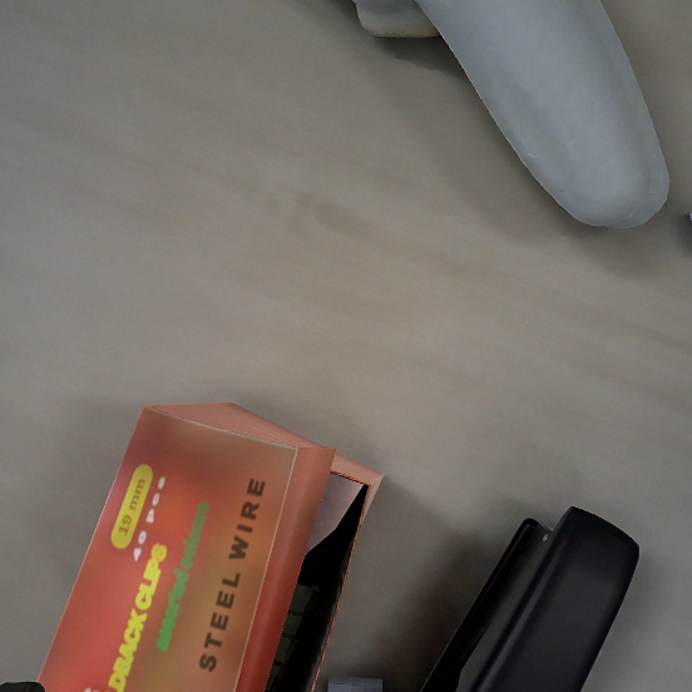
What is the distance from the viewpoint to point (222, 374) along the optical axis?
0.820 feet

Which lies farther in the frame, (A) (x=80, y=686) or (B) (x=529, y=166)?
(B) (x=529, y=166)

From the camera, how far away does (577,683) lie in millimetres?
204

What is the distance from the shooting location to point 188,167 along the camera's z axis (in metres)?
0.25

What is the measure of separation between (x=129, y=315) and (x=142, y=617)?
0.11 m

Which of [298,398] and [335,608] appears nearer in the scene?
[335,608]

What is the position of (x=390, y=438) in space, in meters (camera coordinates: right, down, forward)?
(0.014, 0.028, 0.248)

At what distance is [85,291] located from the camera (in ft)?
0.83

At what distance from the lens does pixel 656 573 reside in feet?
0.80

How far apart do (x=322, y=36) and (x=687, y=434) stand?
0.538ft

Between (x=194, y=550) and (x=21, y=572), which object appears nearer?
(x=194, y=550)

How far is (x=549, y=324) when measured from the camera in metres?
0.25

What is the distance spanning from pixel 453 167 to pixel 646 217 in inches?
2.30

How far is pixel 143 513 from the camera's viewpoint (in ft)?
0.55

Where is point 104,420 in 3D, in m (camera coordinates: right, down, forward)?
(-0.075, 0.023, 0.250)

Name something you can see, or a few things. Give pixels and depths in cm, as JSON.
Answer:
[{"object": "black stapler", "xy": [557, 608], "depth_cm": 20.7}]

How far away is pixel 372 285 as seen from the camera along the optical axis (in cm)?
25.0

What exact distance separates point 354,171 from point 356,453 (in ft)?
0.28
